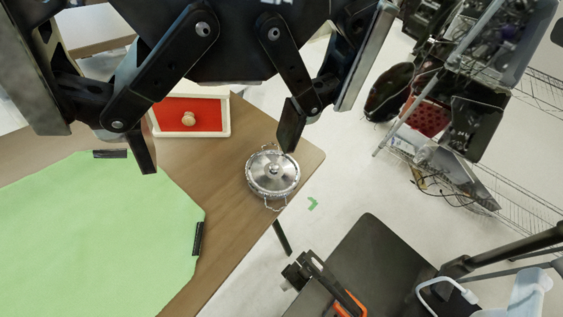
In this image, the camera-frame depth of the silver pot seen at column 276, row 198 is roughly 379 mm.
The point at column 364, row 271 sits 335 mm from the camera.
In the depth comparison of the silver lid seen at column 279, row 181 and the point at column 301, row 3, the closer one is the point at column 301, row 3.
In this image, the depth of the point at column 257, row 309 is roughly 879 mm.
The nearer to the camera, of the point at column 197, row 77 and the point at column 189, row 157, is the point at column 197, row 77.
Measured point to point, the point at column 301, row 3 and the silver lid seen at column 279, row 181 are 310 mm apart.
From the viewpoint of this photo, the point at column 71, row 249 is 292 mm away.
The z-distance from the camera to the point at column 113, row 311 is 262 mm.
